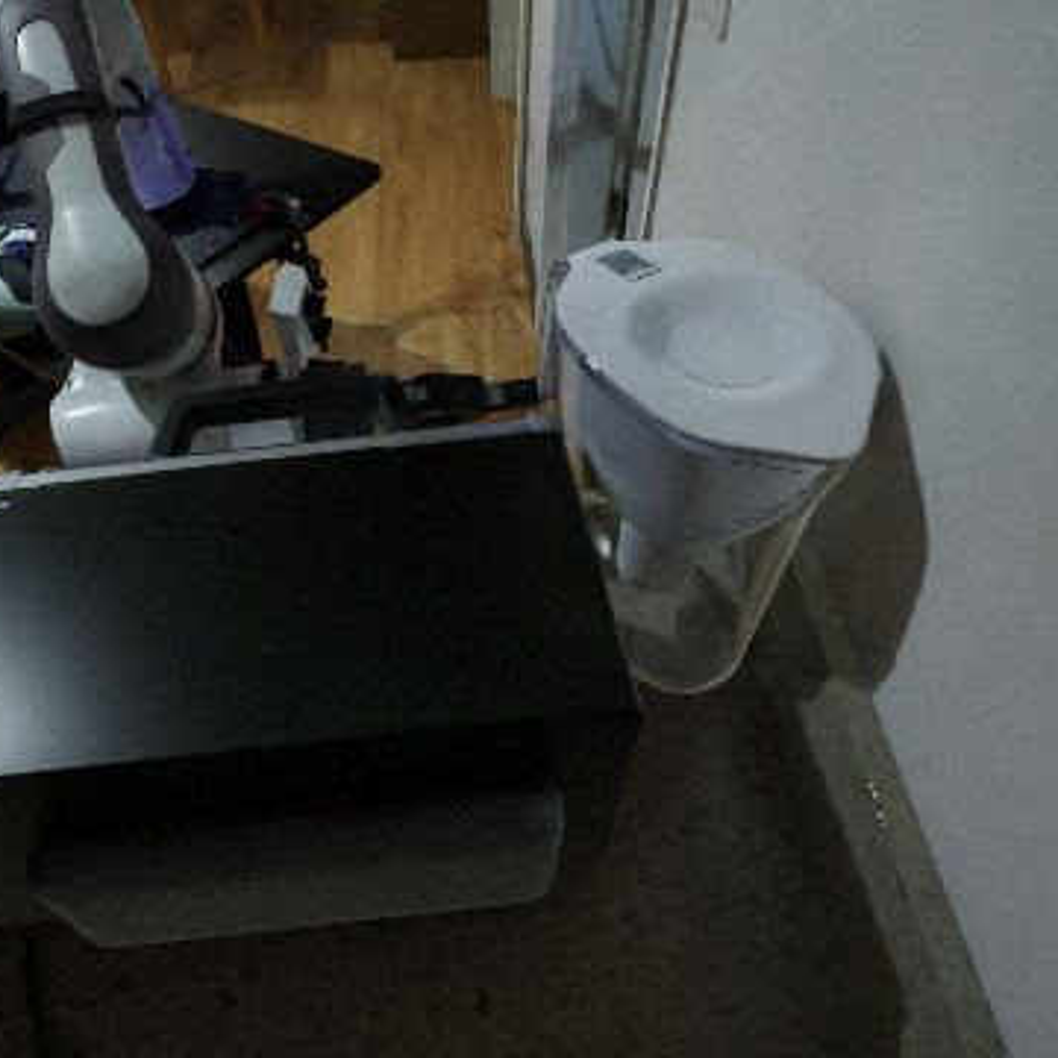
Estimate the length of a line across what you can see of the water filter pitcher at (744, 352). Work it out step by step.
Actual span: about 17.9 cm
Endpoints: (564, 281), (872, 404)
Apparent span = sqrt((872 - 564)^2 + (404 - 281)^2) = 332 px
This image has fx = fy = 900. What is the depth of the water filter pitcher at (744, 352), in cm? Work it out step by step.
Distance from the camera = focal length * actual span / apparent span = 900 * 17.9 / 332 = 48.5 cm
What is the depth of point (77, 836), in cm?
41.5
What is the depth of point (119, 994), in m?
0.528
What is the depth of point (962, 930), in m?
0.429
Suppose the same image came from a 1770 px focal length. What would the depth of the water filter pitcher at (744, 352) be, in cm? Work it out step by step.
Distance from the camera = focal length * actual span / apparent span = 1770 * 17.9 / 332 = 95.4 cm
